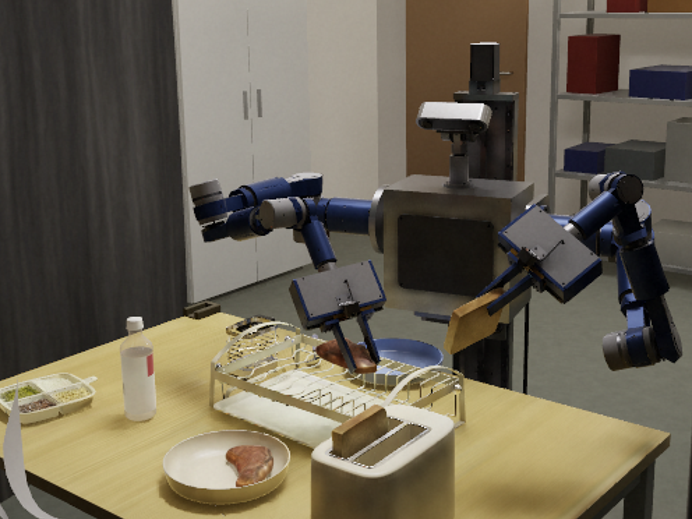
### the brown steak at (251, 462) further than 2 feet from cam
yes

### Find the distance between the white divided dish at (39, 417) and the camera. Say it as you would aloud.
six feet

### Please tell me the depth of the white toaster at (374, 500) as seen from the camera. Say it as you would aloud.
four feet

### Is the white plate at (187, 475) nearer than 9 feet to the camera or not?
yes

### Say whether the bread slice at (462, 320) is located less than 2 feet from the camera that shot this.
no

### Please verify whether the lens is less than 4 feet from the point at (367, 221).
no

### Give me the range from the camera to the point at (477, 223). Say it as you would aloud.
seven feet

### Checking: how far is the white dish rack at (452, 381) from the water bottle at (140, 373)? Say it as you would aloud.
two feet

